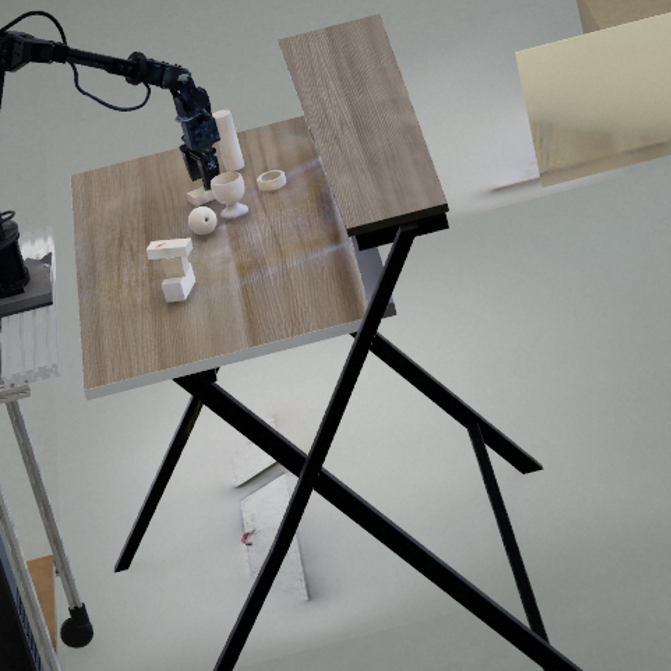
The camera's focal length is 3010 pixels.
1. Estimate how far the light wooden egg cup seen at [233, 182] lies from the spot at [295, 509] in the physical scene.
0.6 meters
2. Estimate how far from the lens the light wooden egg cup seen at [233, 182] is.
4.5 meters
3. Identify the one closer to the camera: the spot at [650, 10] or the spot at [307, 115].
the spot at [307, 115]
